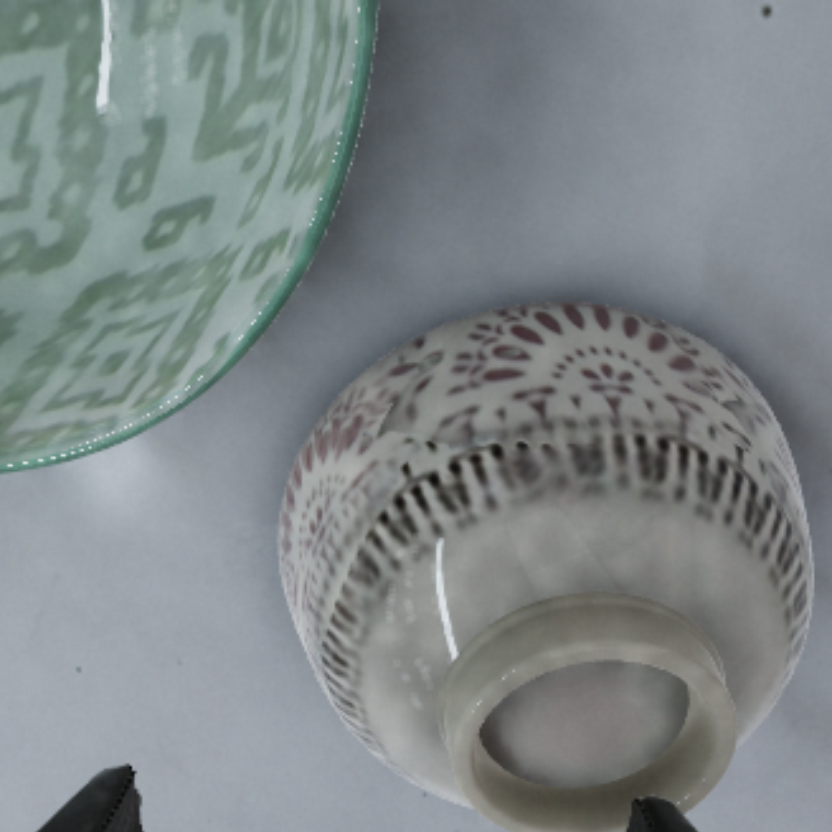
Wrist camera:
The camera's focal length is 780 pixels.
Question: How far is the cream bowl at (x=511, y=653) displaced sideways from the gripper fingers? [millimeters] Answer in JSON. Positive means right.
Answer: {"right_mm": 19}

Question: How far is the spot at pixel (x=29, y=100) displaced sideways from the gripper fingers? [millimeters] Answer in JSON. Use signs: + is right.
Answer: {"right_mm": -59}

Question: gripper pushed 60 mm where it points... still short of the cream bowl at (x=511, y=653)? Answer in JSON.
Answer: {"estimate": false}

Question: Along the approach axis, how far is the spot at pixel (x=29, y=100) ahead of the jaws? [millimeters] Answer in JSON.
Answer: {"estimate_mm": 69}

